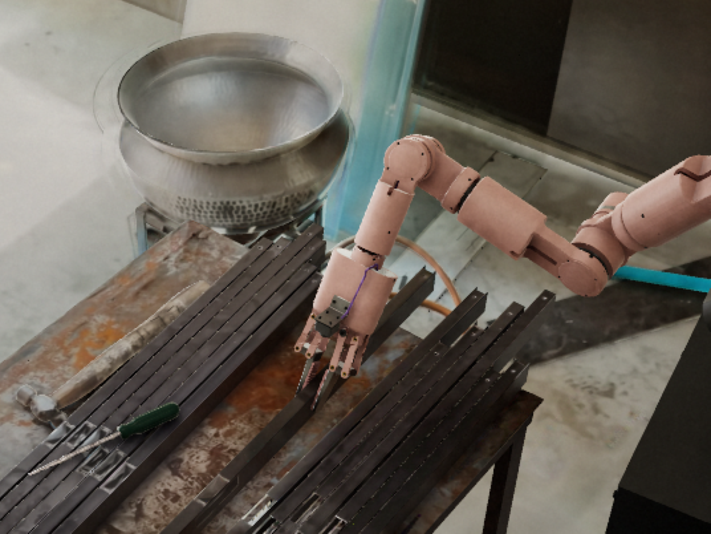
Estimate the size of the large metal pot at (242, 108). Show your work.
True size: about 43.7 cm
Edge pixels: (119, 132), (348, 132)
Size in pixels = 348 - 119 = 229 px
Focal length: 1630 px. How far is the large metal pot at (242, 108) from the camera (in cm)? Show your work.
Distance = focal length * true size / size in pixels = 1630 * 43.7 / 229 = 311.1 cm
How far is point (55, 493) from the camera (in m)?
1.97
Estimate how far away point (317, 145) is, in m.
3.04
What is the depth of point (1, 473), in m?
2.04
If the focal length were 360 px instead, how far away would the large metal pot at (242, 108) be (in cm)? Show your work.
Distance = focal length * true size / size in pixels = 360 * 43.7 / 229 = 68.7 cm
